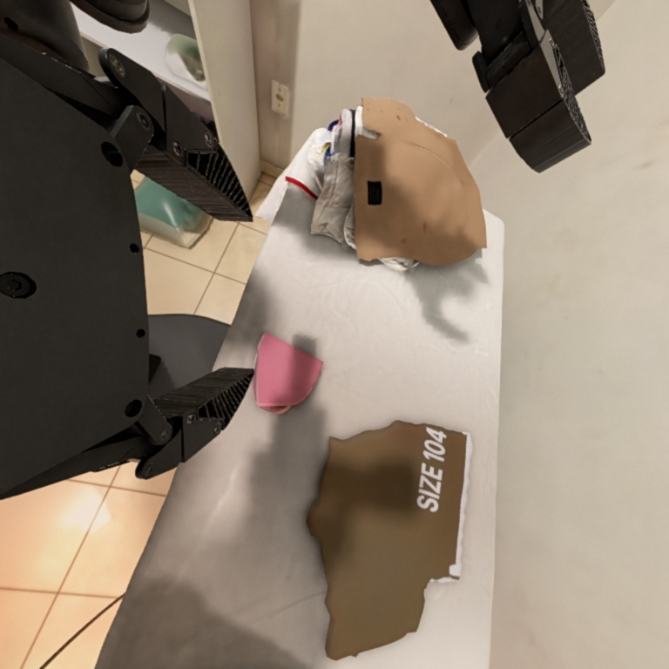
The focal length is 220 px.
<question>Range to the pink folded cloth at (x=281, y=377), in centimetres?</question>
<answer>The pink folded cloth at (x=281, y=377) sits about 29.1 cm away.</answer>
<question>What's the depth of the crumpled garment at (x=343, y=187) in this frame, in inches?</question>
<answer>Its depth is about 13.5 in.</answer>
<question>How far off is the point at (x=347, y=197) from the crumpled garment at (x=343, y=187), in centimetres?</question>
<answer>Somewhere around 1.4 cm.</answer>
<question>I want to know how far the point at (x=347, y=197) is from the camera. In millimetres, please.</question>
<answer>Looks like 353 mm.</answer>
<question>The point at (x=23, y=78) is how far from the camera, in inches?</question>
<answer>Estimated at 1.7 in.</answer>
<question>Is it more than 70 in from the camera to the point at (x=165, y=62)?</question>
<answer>No</answer>
